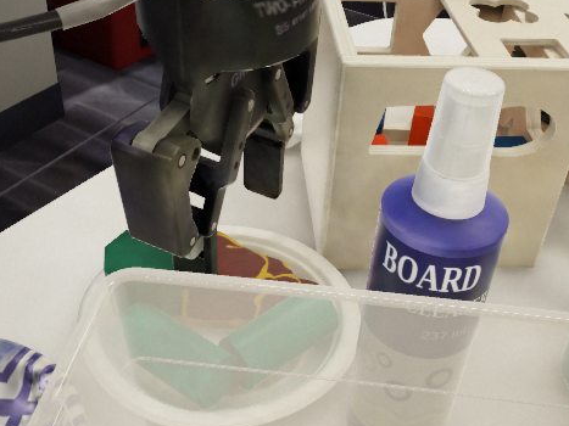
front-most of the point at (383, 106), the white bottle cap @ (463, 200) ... The white bottle cap @ (463, 200).
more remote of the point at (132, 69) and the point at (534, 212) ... The point at (132, 69).
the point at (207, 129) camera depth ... 0.300m.
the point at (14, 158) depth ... 1.844m.
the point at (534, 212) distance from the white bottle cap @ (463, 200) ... 0.191m.
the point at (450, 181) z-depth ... 0.271m.
